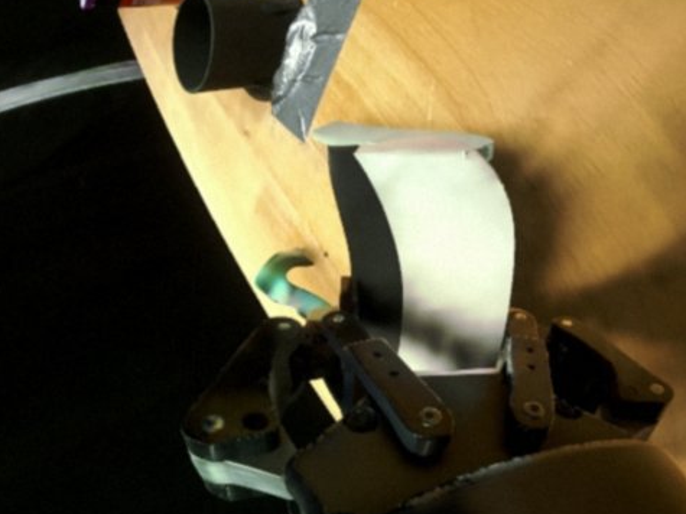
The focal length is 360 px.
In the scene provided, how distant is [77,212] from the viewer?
573mm

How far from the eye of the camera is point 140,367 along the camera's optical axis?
48.0cm

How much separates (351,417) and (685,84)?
17.2cm

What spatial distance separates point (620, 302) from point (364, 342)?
13.1 centimetres

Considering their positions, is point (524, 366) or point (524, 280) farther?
point (524, 280)

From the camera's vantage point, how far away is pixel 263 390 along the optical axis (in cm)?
8.4

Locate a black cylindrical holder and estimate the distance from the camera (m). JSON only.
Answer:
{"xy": [262, 33], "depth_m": 0.206}

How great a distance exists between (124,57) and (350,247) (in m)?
0.87

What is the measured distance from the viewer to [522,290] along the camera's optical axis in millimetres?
173

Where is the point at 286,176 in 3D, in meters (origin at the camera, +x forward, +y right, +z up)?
(0.286, -0.046, 0.066)

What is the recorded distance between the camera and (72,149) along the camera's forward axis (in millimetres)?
631

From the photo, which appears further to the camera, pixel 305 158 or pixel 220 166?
pixel 220 166

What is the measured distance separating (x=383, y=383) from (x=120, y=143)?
2.877ft

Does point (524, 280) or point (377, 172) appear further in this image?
point (524, 280)

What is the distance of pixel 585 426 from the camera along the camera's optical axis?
0.07 metres

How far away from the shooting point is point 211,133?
360 millimetres

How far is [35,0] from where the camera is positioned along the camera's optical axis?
406 millimetres

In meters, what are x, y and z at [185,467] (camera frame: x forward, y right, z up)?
(0.458, -0.247, -0.331)
